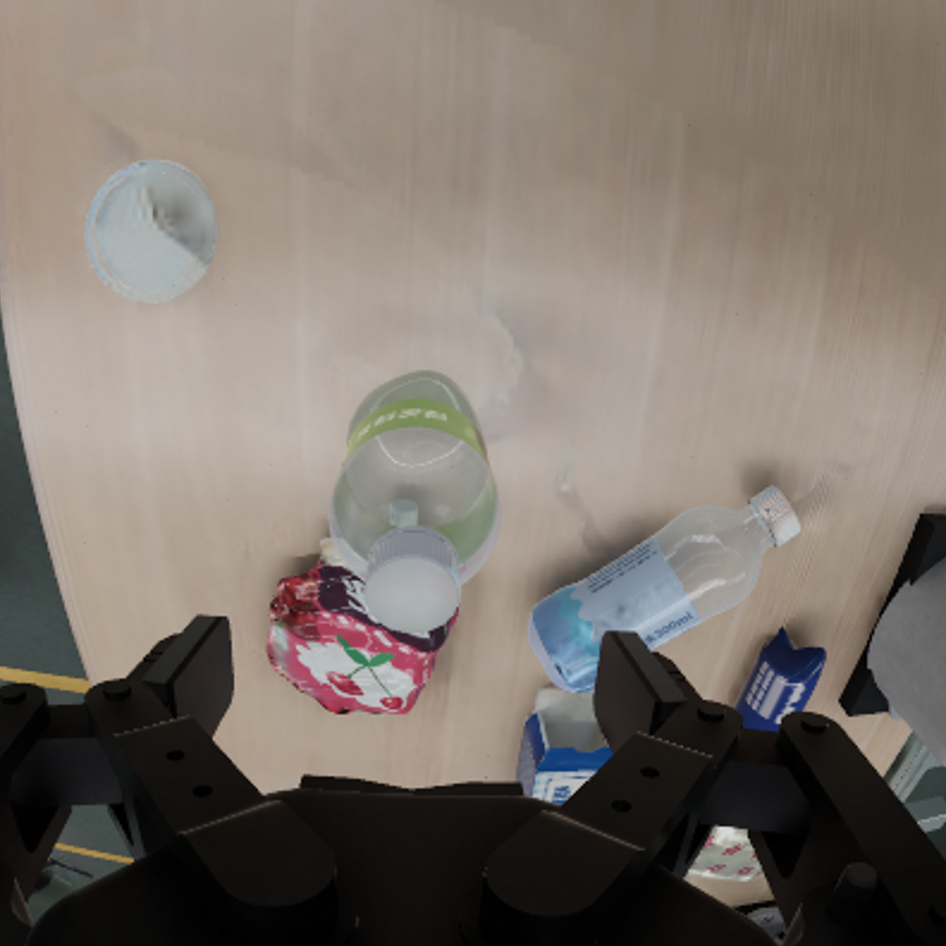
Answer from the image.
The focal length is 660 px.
Q: How much more forward travel do the fingers need to be level with the clear bottle @ column 447, row 488 (cm)? Leave out the unit.
A: 7.7
Q: I need the distance between the fingertips and the spot at column 84, row 256. [cm] Leave out the unit.
A: 28.2
Q: From the fingertips, how far forward (along the gripper axis) is the spot at column 498, row 469 (cm)? Leave out the unit.
A: 20.8
Q: how far is the spot at column 438, row 361 in front of gripper along the direction its pointing
[cm] Leave out the unit.
A: 19.3
Q: For this frame, decide whether the end effector is aligned with the spot at column 438, row 361 to within 5 cm.
A: No
Q: Left or right: which way must the jaws travel to line up with the clear bottle @ column 447, row 488?
A: right
